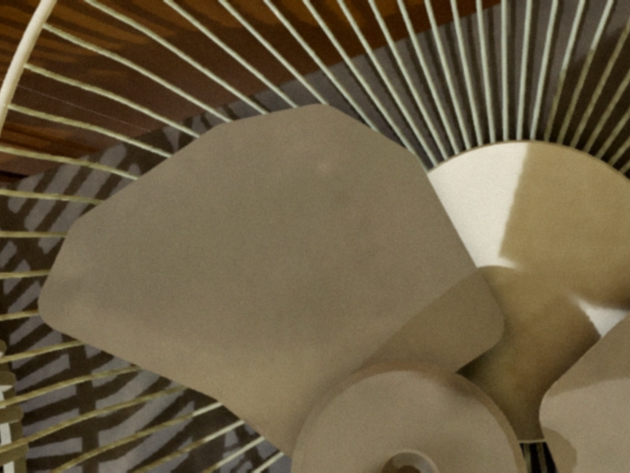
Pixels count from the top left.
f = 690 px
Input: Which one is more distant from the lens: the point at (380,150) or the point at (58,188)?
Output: The point at (58,188)
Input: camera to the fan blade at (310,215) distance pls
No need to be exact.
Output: 16 cm
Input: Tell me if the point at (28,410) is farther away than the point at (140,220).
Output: Yep
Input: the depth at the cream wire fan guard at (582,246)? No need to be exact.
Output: 16 cm
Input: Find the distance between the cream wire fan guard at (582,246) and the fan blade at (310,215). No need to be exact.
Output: 6 cm
